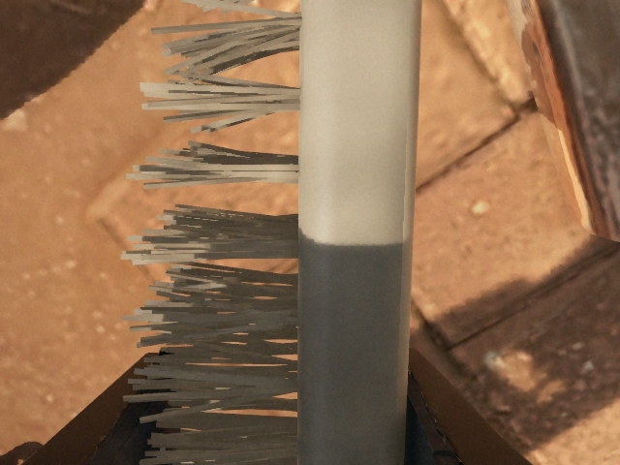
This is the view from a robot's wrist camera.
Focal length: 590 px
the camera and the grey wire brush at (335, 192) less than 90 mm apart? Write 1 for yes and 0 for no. 1
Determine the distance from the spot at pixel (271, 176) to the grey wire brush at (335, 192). about 8 mm
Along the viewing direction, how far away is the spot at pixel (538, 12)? about 240 mm
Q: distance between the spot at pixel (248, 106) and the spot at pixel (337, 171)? about 13 mm
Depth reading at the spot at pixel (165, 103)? about 63 mm
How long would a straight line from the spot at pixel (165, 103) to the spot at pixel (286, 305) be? about 31 mm
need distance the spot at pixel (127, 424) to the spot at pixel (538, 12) about 234 mm
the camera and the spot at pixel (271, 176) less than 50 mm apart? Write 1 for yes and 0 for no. 0
